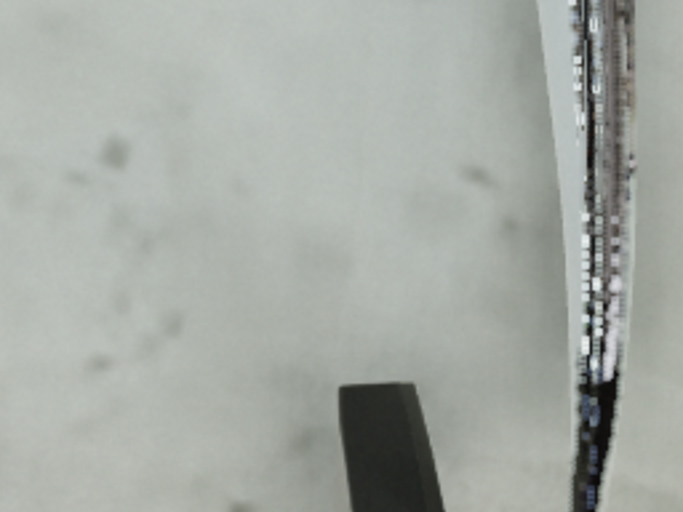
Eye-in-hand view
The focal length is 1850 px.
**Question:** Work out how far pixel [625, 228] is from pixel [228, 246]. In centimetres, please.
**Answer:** In the real scene, pixel [625, 228] and pixel [228, 246] are separated by 3.7 cm, point to point.

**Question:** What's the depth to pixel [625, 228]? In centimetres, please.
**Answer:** The camera sees pixel [625, 228] at a depth of 15.7 cm.

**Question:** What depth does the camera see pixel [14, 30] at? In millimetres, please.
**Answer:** The distance between the lens and pixel [14, 30] is 157 mm.

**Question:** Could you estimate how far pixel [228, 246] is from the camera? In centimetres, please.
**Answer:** Pixel [228, 246] is at a depth of 17.0 cm.

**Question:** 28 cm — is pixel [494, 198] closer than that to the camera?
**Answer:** Yep.

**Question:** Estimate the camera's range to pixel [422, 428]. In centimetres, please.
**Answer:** Seen from the camera, pixel [422, 428] lies at a depth of 15.7 cm.

